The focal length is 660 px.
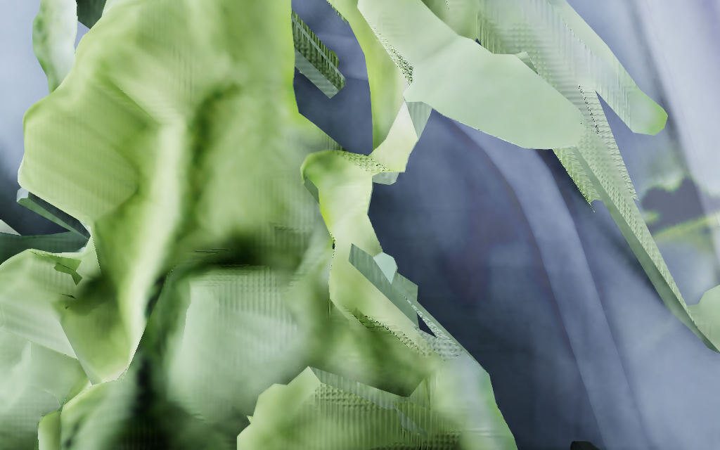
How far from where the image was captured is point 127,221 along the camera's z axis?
0.100m

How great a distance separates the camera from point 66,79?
0.288ft

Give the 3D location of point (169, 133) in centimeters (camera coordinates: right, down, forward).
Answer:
(-2.7, -1.3, 9.4)

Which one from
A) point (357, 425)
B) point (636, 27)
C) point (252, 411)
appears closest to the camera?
point (357, 425)

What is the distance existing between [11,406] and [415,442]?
3.49 inches

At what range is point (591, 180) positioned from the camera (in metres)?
0.085

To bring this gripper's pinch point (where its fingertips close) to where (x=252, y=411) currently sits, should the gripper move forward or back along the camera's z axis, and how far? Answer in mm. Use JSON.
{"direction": "back", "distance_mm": 21}

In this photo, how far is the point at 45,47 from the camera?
0.350 ft

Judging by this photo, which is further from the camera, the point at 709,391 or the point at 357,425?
the point at 709,391

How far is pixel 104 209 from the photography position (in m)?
0.099

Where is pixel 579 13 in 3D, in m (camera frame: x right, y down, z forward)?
(0.047, -0.046, 0.143)

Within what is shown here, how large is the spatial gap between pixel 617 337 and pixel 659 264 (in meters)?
0.067

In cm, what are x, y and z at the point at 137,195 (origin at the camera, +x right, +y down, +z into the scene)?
(-3.3, -0.4, 10.0)

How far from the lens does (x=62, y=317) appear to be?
100mm

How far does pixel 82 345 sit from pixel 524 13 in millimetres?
80

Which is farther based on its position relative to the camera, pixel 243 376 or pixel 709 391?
pixel 709 391

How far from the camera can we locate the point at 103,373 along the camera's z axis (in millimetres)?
102

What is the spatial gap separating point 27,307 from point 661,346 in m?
0.127

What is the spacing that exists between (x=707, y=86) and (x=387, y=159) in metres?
0.093

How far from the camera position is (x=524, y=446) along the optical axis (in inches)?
5.98

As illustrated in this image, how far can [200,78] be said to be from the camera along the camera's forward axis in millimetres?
92

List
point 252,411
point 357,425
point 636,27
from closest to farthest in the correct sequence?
1. point 357,425
2. point 252,411
3. point 636,27

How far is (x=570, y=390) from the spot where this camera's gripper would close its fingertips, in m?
0.058

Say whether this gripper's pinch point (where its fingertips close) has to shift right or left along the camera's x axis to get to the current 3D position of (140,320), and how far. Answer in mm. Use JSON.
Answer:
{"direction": "left", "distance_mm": 35}

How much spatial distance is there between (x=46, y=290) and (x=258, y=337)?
1.36 inches

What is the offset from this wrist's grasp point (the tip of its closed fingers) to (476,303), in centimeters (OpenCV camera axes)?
(2.4, -2.4, 3.7)
